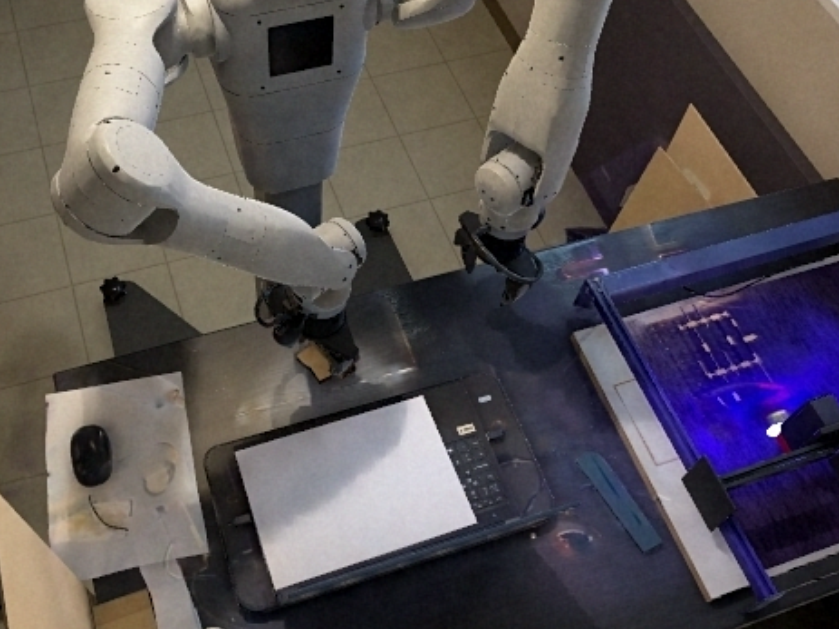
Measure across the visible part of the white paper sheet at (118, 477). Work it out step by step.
True size ≈ 21.1 cm
Edges: (47, 489), (193, 466)
Size in the image = √((193 - 47)² + (489 - 466)²) = 148 px
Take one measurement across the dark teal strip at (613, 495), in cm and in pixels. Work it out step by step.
True size ≈ 16.5 cm
Edges: (584, 455), (653, 548)
Size in the image = √((653 - 584)² + (548 - 455)²) = 116 px
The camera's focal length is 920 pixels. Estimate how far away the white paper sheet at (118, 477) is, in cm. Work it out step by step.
Depth = focal length × true size / size in the image = 920 × 21.1 / 148 = 131.2 cm
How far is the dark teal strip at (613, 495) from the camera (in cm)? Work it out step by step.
Depth = focal length × true size / size in the image = 920 × 16.5 / 116 = 130.9 cm
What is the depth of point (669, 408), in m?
1.356
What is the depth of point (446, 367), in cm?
146.7
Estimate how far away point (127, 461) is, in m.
1.357
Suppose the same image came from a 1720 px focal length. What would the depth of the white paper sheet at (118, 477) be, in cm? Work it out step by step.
Depth = focal length × true size / size in the image = 1720 × 21.1 / 148 = 245.2 cm
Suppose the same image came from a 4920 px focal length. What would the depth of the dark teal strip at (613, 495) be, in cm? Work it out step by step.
Depth = focal length × true size / size in the image = 4920 × 16.5 / 116 = 699.8 cm
